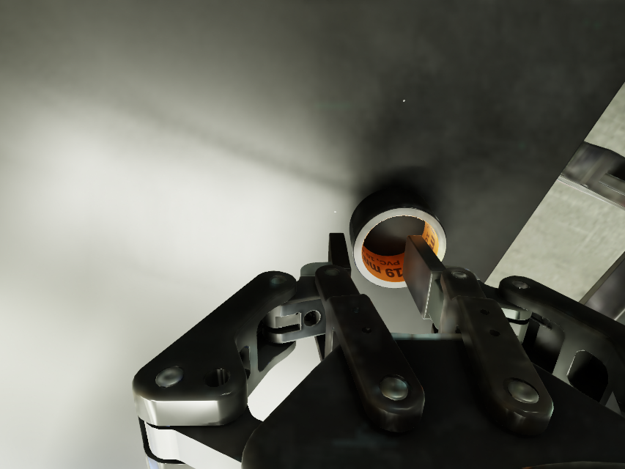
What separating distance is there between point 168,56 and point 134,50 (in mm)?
14

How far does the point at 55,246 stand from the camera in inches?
8.23

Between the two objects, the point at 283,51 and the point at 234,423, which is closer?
the point at 234,423

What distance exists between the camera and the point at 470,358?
86 millimetres

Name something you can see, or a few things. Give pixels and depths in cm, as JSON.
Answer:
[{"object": "small tape roll", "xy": [383, 208], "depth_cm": 17.1}]

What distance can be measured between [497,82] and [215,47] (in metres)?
0.129

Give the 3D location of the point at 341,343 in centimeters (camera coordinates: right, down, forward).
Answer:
(0.7, 2.7, 8.9)

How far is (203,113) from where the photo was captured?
174 millimetres

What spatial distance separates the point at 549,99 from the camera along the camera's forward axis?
6.68 inches

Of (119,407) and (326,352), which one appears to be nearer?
(326,352)

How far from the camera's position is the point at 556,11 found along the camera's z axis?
0.153 meters

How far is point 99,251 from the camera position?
210mm

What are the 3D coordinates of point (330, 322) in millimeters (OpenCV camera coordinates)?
(5, 24, 101)

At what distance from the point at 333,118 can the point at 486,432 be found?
14.3 centimetres

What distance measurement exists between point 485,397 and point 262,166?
14.5 cm

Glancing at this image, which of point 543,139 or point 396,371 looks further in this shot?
point 543,139

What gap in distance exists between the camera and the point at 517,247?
1.031 m

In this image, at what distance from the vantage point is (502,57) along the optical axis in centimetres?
16.2
